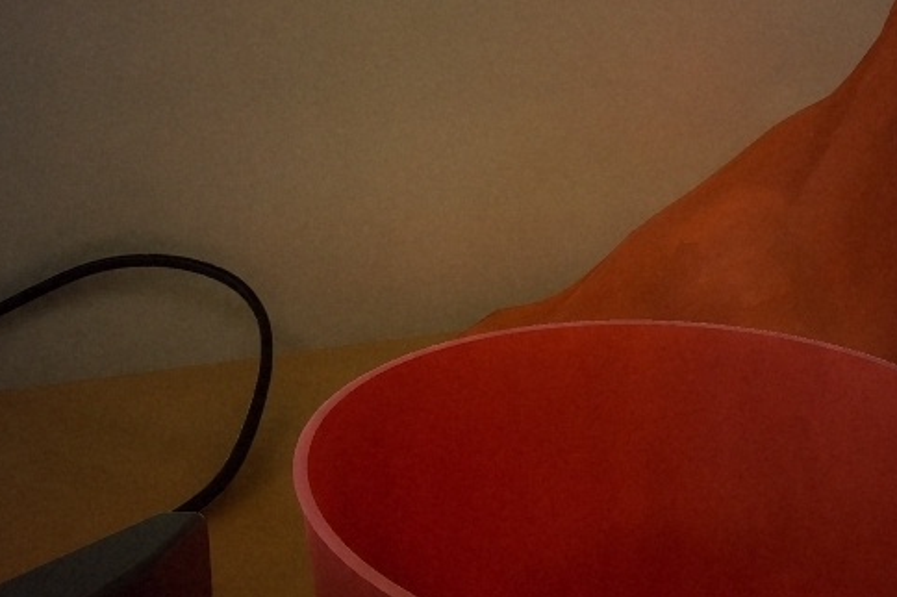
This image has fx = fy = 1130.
### Before grasping the point at 443,101, what lateral and vertical alignment move is needed (mm)? Tell me briefly.
You'd go 49 mm to the left and 13 mm up.

### What's the distance between the gripper's fingertips and the point at 745,429 (mm)? Tell me briefly.
Distance is 48 mm.

### How much left-right adjustment before the fingers are lined up with the black cable (mm)? Tell me briefly.
Close to 159 mm to the left.

### Does reaching the point at 757,457 mean moving the hand left or right? Tell me briefly.
The point at 757,457? right.

